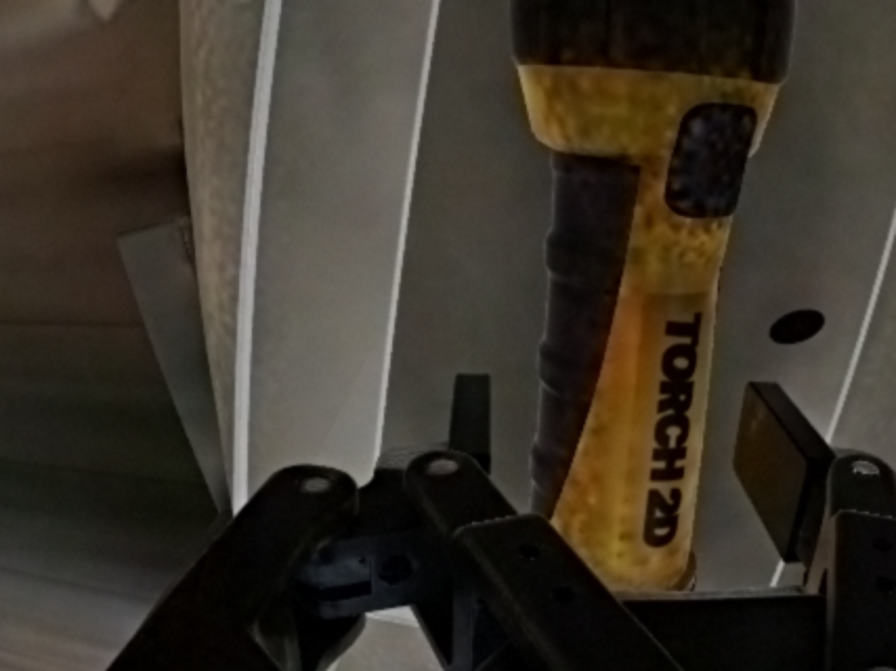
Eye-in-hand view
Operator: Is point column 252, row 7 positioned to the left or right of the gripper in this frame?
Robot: left
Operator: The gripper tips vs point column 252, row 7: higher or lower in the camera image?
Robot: lower
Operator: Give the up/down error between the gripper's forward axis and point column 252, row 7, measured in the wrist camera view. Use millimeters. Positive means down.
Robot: -92
